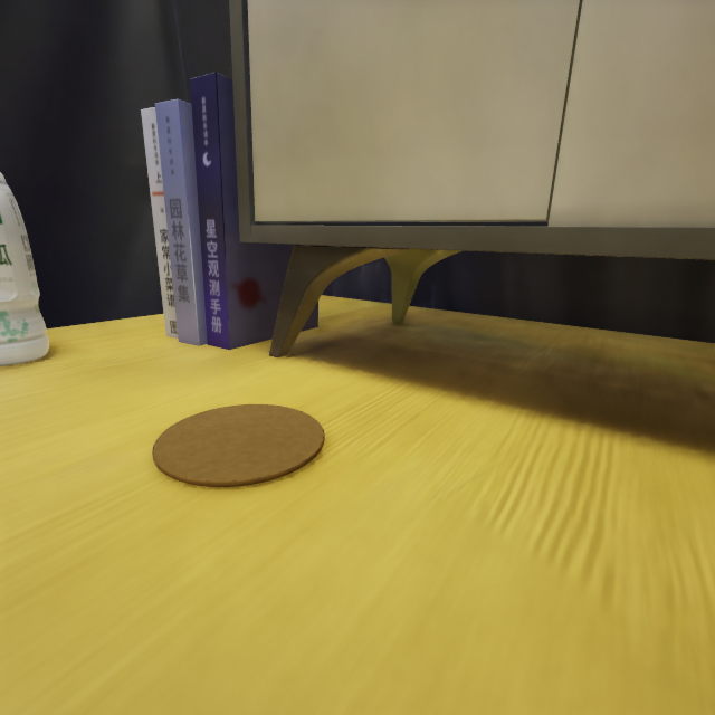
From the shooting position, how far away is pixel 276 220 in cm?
36.3

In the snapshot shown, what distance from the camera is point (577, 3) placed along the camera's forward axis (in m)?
0.212

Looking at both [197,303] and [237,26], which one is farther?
[197,303]

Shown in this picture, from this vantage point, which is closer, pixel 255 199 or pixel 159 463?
pixel 159 463

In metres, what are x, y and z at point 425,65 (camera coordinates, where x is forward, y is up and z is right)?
(0.262, 0.192, 0.044)

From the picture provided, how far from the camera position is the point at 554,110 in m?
0.228

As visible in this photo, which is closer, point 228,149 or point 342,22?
point 342,22

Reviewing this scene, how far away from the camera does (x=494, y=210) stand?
0.843 ft

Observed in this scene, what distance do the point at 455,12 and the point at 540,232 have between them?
146 millimetres

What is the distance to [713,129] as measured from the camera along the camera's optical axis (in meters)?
0.194

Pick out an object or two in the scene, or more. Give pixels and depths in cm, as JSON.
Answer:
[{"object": "round brown coaster", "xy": [280, 436], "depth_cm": 24.3}, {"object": "light blue book", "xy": [174, 177], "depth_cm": 41.2}]

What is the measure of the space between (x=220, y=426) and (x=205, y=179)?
0.915 ft

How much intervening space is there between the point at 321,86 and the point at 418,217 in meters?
0.132

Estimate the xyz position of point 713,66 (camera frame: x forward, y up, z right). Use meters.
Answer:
(0.189, 0.138, 0.169)

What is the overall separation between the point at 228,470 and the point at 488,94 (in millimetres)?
267

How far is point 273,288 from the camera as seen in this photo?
48.3 cm

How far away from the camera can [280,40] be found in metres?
0.321

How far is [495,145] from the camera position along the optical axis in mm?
249
